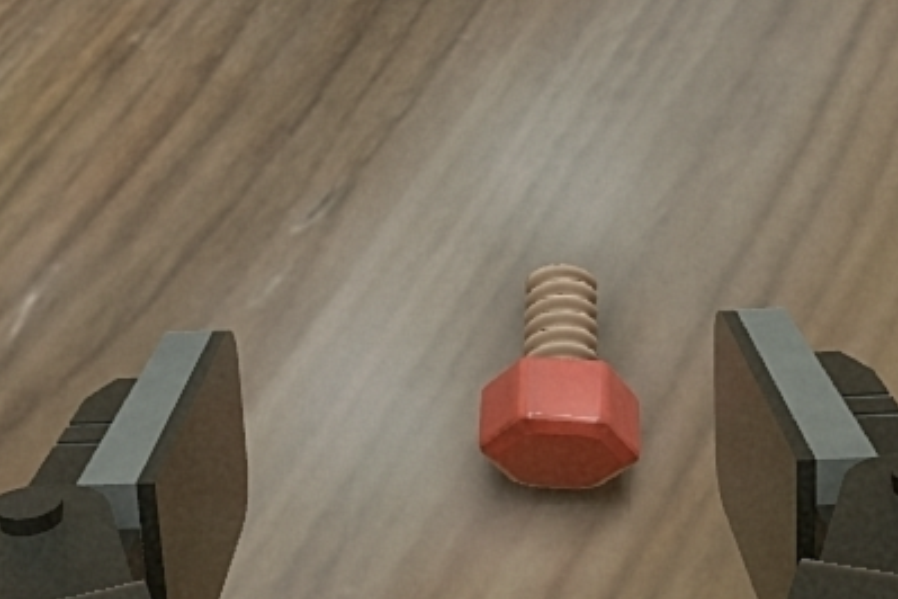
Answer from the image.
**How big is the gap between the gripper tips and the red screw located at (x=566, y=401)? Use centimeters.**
6.8 centimeters

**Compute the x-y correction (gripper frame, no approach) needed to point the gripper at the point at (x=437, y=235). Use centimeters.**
0.6 centimeters to the left, 1.3 centimeters down

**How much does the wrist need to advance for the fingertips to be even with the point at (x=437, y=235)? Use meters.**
0.103 meters

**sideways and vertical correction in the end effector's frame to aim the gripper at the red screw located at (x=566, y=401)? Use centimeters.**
1.4 centimeters to the right, 2.6 centimeters down

